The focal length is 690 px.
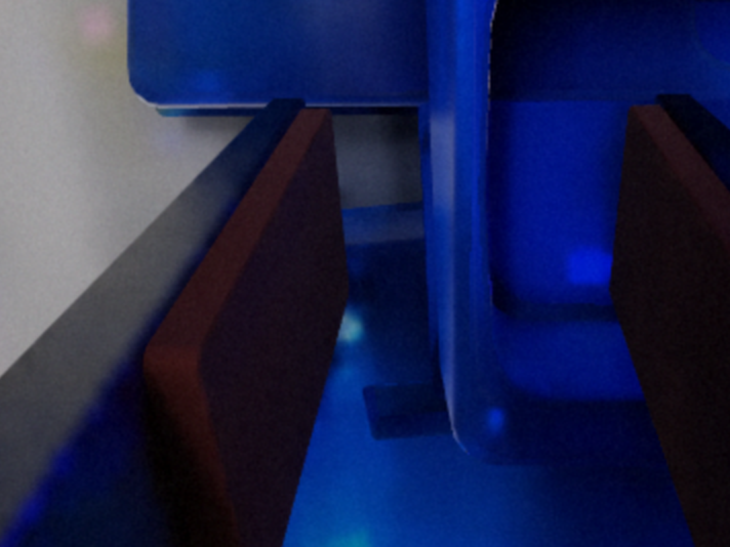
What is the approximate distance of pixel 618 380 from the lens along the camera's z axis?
8.2 cm

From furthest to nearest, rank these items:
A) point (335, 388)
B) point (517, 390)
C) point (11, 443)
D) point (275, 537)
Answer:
point (335, 388) > point (517, 390) > point (275, 537) > point (11, 443)

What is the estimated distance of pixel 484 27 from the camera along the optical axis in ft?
0.225

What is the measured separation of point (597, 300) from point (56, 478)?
81 mm

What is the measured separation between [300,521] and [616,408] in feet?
0.219

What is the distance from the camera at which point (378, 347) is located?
113 millimetres

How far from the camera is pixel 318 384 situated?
0.220ft

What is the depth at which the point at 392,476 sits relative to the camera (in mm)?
120

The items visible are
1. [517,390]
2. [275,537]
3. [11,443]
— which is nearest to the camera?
[11,443]

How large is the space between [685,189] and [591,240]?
0.046m

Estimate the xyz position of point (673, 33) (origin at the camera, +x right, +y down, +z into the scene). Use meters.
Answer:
(0.041, -0.032, 0.085)

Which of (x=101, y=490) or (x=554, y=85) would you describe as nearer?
(x=101, y=490)

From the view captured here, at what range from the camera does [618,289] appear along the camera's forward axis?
0.074m

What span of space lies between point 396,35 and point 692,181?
0.051 metres

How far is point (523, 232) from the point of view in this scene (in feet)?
0.316

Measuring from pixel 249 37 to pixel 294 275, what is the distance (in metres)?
0.048

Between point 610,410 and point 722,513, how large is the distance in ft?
0.111

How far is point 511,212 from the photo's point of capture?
0.096 metres

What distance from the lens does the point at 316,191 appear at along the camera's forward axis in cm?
6.5

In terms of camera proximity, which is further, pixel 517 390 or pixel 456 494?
pixel 456 494

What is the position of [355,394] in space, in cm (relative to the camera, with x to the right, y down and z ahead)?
(-0.1, 2.0, 11.6)

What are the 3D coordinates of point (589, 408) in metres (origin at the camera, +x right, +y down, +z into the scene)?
(0.026, 0.016, 0.078)

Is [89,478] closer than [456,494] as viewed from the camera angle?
Yes
